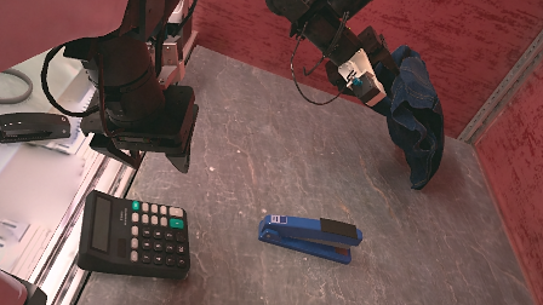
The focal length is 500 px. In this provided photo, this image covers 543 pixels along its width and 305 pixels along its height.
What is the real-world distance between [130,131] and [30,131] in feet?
1.150

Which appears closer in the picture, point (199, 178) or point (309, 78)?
point (199, 178)

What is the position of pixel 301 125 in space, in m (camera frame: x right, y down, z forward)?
(0.060, -0.056, 1.057)

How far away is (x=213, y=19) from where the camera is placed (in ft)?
3.909

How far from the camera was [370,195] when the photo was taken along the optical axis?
95.4cm

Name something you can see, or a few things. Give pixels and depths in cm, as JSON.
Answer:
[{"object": "grey ring", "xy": [5, 99], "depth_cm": 77.0}, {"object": "black calculator", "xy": [165, 243], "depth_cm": 66.4}, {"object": "black stapler", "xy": [45, 122], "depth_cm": 73.1}, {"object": "blue stapler", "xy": [293, 234], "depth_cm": 76.0}]

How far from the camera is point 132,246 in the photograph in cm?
63.5

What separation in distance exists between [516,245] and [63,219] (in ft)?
2.823

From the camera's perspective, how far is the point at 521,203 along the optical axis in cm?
106.4

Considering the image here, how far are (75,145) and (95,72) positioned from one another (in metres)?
0.388

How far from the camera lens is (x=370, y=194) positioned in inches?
37.68

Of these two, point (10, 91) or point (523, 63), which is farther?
point (523, 63)

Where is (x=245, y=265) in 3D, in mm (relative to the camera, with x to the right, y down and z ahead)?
(-37, 162, 714)

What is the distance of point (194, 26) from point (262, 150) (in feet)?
1.423

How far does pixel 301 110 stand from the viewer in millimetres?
1102

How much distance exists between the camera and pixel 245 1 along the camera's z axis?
1.159 metres

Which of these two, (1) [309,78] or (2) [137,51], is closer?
(2) [137,51]

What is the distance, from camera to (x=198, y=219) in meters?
0.747
